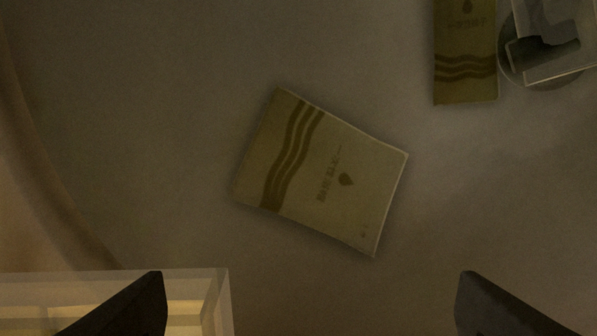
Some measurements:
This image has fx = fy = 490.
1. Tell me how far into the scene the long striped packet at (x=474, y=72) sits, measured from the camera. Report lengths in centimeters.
32.2 cm
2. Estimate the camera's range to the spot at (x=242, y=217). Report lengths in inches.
11.1 in
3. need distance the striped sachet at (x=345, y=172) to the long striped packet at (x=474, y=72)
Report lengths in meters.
0.111 m
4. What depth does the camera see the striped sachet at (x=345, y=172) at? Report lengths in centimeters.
29.9 cm
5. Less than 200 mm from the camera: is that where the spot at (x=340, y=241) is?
no
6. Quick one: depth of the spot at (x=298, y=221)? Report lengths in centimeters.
28.8 cm
